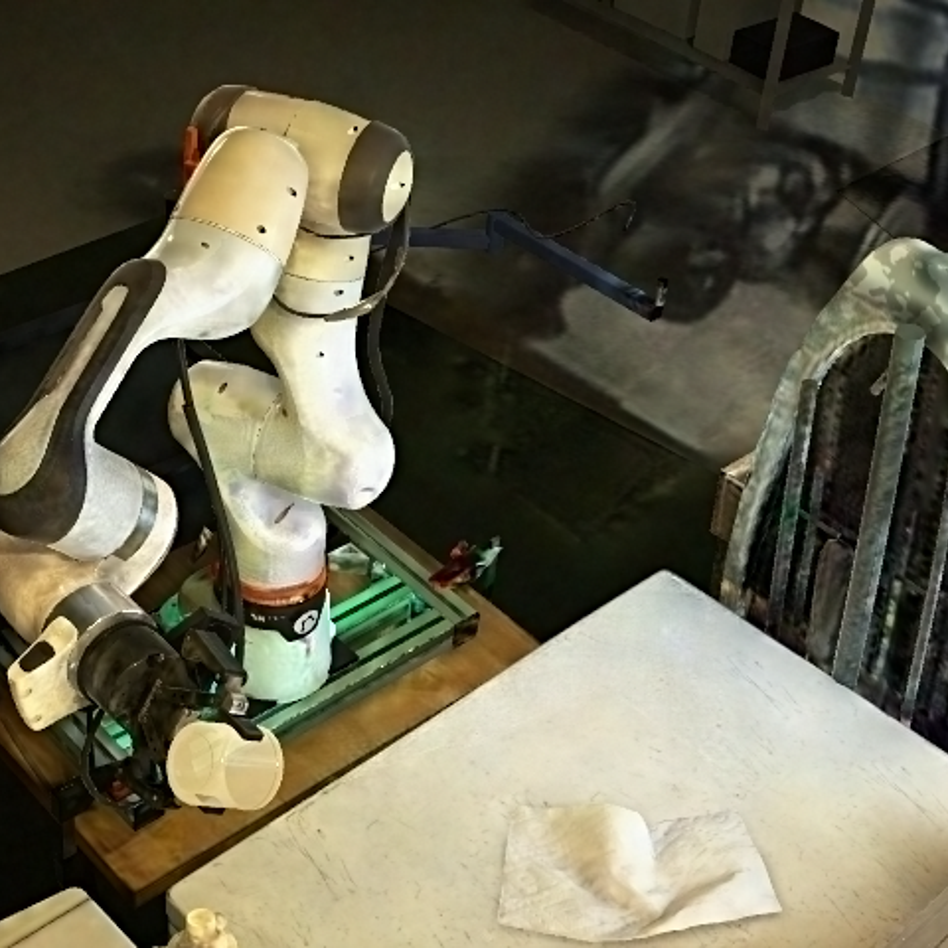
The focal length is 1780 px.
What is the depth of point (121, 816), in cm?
194.1
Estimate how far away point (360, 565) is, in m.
2.266
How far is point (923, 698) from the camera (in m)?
1.967
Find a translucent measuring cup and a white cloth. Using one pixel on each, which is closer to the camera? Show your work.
Translucent measuring cup: at (194, 763), depth ≈ 134.9 cm
White cloth: at (573, 856), depth ≈ 174.1 cm
Compare the depths: 134.9 < 174.1
Closer: translucent measuring cup
